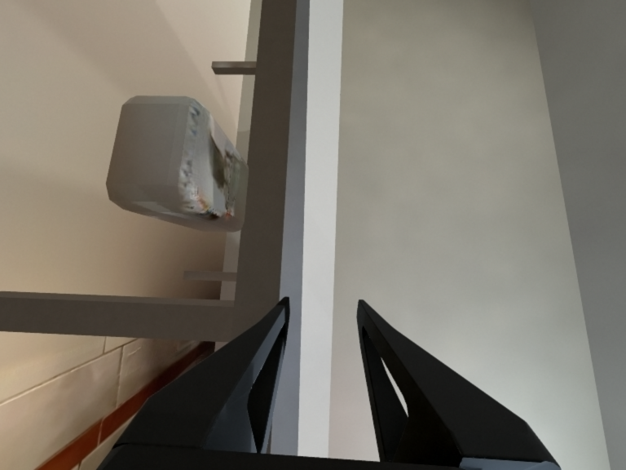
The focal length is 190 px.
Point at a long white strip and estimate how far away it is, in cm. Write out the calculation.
Pixel: (315, 211)
Edge pixels: (304, 227), (335, 229)
Size in the image = sqrt((335 - 304)**2 + (229 - 227)**2) = 31 px
Real size ~ 1.6 cm
Distance = focal length * real size / size in the image = 190 * 1.6 / 31 = 9.8 cm
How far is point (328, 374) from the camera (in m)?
0.10
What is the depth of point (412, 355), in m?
0.06
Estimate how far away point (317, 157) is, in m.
0.10
